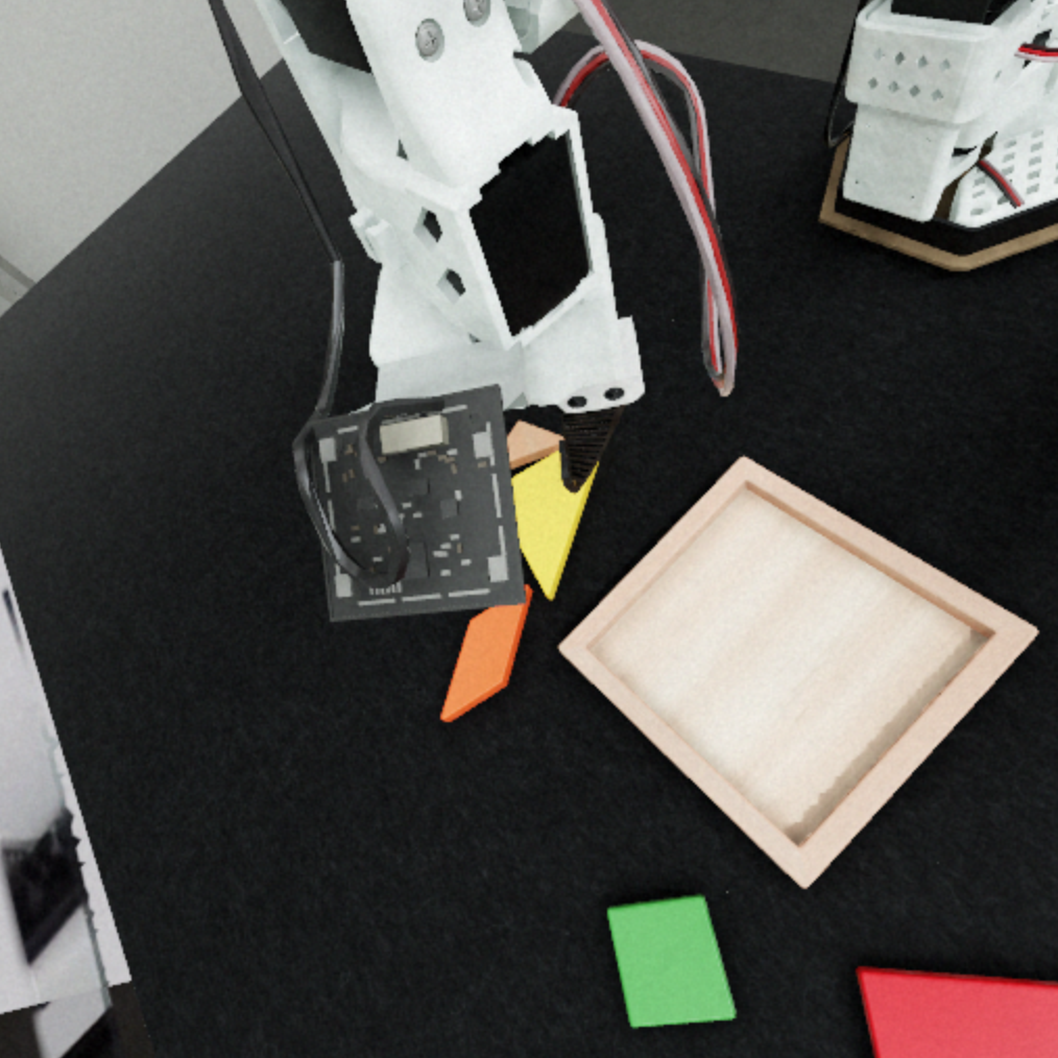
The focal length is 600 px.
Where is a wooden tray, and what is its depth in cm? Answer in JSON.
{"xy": [794, 599], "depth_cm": 24.9}
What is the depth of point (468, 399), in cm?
10.6
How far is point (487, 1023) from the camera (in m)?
0.230
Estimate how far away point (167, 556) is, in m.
0.401
